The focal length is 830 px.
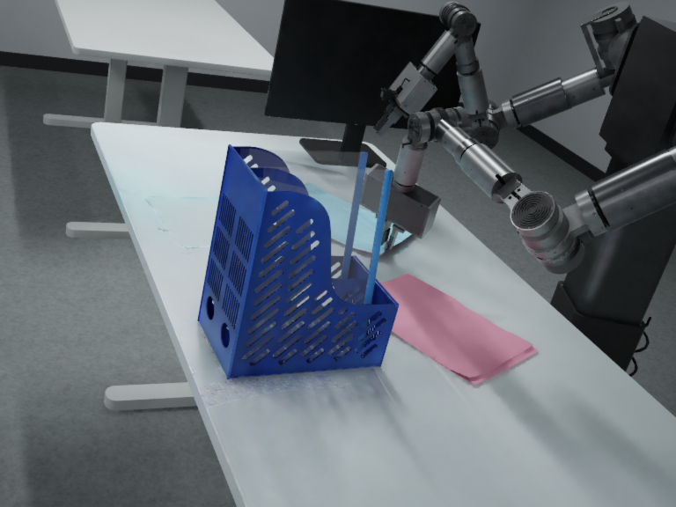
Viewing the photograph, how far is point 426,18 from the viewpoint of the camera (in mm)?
2058

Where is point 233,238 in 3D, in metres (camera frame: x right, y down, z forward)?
(-0.153, -0.021, 1.214)

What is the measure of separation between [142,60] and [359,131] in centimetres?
98.1

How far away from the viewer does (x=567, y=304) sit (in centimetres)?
177.5

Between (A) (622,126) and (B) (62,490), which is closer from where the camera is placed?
(A) (622,126)

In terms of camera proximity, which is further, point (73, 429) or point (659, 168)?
point (73, 429)

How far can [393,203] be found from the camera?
5.361 feet

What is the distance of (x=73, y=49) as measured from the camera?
2.68m

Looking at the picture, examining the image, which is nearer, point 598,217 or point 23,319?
point 598,217

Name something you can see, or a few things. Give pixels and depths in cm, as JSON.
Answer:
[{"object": "blue slide bar", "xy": [385, 194], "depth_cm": 128.7}, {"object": "blue document holder", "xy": [229, 293], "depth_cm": 123.1}, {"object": "pink paper sheet", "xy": [490, 373], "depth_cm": 141.2}]

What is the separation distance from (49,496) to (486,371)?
1.15 metres

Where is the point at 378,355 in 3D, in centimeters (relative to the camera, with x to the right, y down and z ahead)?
(6.6, 16.5, 134.6)

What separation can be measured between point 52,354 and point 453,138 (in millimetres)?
1523

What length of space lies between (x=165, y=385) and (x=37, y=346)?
42.3cm

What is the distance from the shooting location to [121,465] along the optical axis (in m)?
2.10

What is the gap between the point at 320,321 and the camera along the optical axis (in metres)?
1.26

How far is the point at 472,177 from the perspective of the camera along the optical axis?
1407 mm

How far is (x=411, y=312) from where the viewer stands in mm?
1543
